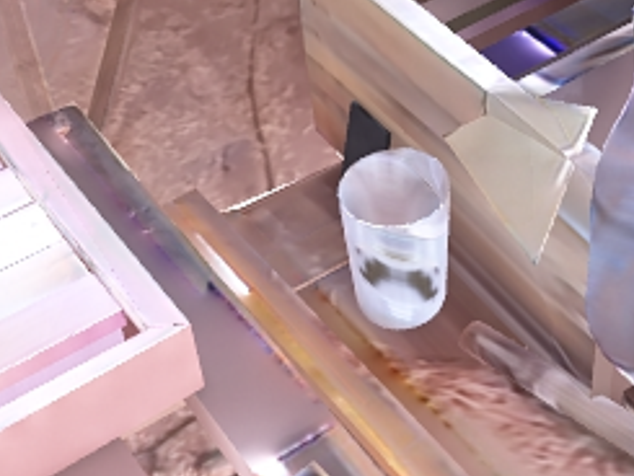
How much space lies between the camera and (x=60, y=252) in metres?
1.621

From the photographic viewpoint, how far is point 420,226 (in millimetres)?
1619

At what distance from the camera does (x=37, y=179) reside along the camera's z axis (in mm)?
1706

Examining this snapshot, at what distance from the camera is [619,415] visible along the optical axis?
159.7 centimetres

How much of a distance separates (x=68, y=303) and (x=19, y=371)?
0.300 ft

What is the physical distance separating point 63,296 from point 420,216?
466mm

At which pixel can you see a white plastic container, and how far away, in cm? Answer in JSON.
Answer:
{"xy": [392, 195], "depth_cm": 174.6}

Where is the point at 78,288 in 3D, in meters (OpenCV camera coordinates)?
(-0.255, 0.054, 1.539)

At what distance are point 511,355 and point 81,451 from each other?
1.662ft

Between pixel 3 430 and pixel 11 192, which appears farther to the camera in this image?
pixel 11 192

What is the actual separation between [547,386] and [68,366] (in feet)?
1.782

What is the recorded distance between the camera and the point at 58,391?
147.1 centimetres

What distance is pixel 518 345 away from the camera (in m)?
1.688

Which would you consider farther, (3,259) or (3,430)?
(3,259)

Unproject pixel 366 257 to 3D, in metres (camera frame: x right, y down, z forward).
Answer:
(0.057, 0.023, 1.664)

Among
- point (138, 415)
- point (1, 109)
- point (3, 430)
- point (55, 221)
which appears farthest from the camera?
point (1, 109)

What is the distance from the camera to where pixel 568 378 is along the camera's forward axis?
1641mm

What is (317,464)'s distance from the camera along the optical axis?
1450mm
